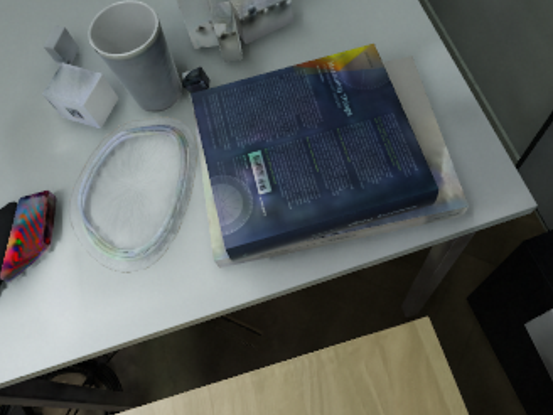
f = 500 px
| depth of the colourful rectangular block near (21, 226) (centimetres) | 63.0 |
| farther from camera (the spot at pixel (59, 405) vs the spot at pixel (294, 198)) | spot at pixel (59, 405) |
| range to the spot at pixel (343, 0) (centimetres) | 75.2 |
| which nearer the dark blue book near (326, 142) or the spot at pixel (272, 336) | dark blue book near (326, 142) |
| camera range to the spot at pixel (302, 363) (centimetres) | 58.7 |
| point-to-point distance the colourful rectangular block near (21, 226)–the dark blue book near (326, 142) (centimetres) | 39.2 |
| distance between the spot at pixel (302, 363) and the spot at pixel (59, 405) (centimetres) | 54.2 |
